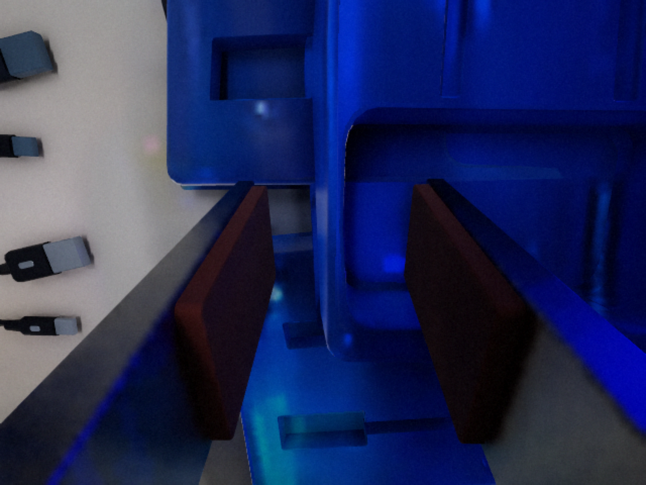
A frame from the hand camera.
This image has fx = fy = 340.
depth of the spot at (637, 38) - 67 millimeters
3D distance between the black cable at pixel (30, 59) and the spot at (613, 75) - 164 millimeters
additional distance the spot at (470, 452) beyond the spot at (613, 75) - 54 millimeters
